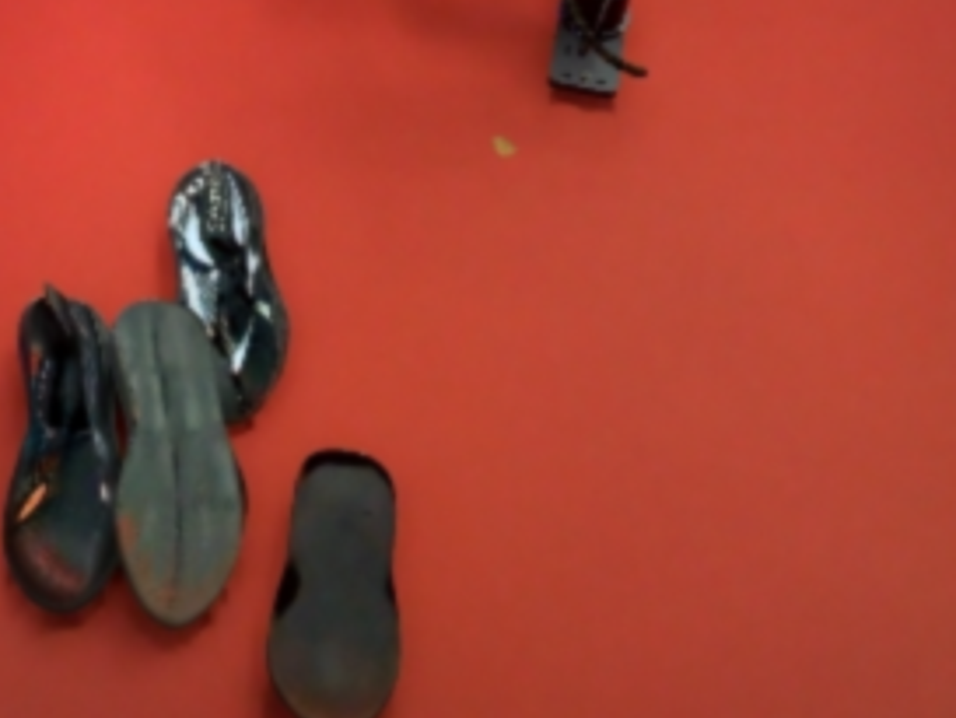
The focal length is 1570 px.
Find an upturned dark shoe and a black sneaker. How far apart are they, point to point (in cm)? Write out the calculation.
Upturned dark shoe: pixel (351, 667), depth ≈ 112.6 cm
Black sneaker: pixel (75, 478), depth ≈ 119.4 cm
Gap across the image ≈ 24.9 cm
Depth gap = 119.4 - 112.6 = 6.8 cm
Distance = √(gap across the image² + depth gap²) = √(24.9² + 6.8²) = 25.8 cm
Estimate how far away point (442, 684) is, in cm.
117.0
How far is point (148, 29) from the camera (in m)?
1.555
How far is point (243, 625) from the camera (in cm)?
118.0
